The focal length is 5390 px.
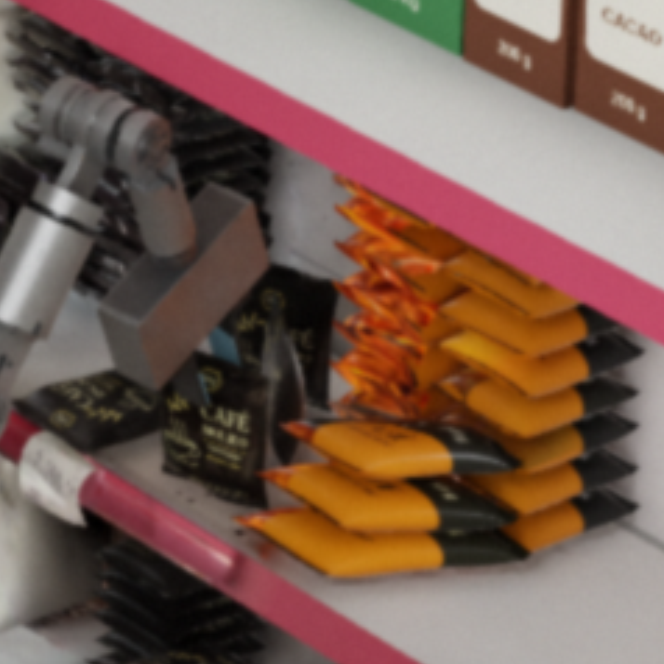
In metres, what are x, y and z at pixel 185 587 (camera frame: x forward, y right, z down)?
(4.842, -0.132, 0.229)

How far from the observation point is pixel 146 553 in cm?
488.5

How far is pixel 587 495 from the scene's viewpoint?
14.519ft

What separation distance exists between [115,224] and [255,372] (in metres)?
0.201

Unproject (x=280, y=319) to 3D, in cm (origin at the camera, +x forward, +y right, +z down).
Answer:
(450.3, -4.3, -1.0)

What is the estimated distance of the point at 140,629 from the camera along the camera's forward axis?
16.087ft

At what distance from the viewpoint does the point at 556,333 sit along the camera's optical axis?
4.315m

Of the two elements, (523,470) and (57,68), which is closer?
(523,470)

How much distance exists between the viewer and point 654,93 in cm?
407.2

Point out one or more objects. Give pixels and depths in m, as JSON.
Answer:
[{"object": "red price rail", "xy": [364, 657], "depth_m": 4.268}]

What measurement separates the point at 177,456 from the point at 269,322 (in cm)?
15.7

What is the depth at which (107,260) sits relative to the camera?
4747 mm

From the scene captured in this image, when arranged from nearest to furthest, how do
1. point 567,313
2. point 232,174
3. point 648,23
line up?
point 648,23 → point 567,313 → point 232,174

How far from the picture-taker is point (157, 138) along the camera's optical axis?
4.203m

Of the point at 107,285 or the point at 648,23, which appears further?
the point at 107,285

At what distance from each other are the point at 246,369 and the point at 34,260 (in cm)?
47.5

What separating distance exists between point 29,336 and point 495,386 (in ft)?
1.304

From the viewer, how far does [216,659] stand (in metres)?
4.815
